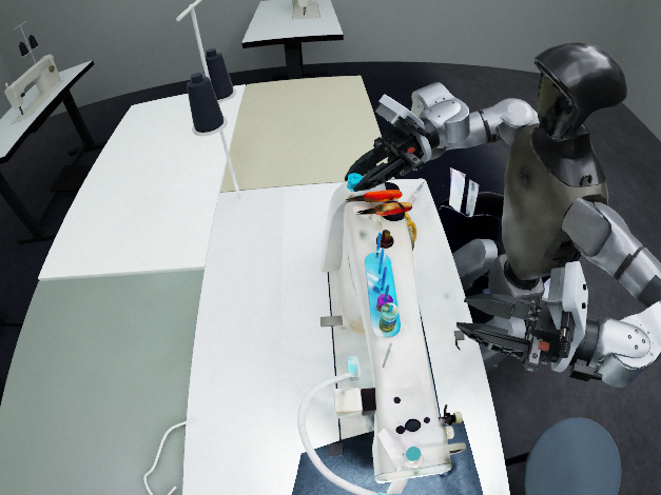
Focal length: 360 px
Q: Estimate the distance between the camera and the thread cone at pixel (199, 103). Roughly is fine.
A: approximately 0.62 meters
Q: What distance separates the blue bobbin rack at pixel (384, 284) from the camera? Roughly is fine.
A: approximately 0.48 meters
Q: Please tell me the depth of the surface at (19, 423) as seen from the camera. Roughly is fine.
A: approximately 0.54 meters
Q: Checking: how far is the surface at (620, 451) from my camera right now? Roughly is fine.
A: approximately 1.03 meters
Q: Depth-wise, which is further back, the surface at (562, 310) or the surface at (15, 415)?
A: the surface at (15, 415)
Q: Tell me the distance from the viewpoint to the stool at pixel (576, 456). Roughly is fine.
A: approximately 0.68 meters
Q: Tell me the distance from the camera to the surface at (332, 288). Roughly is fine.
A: approximately 0.76 meters
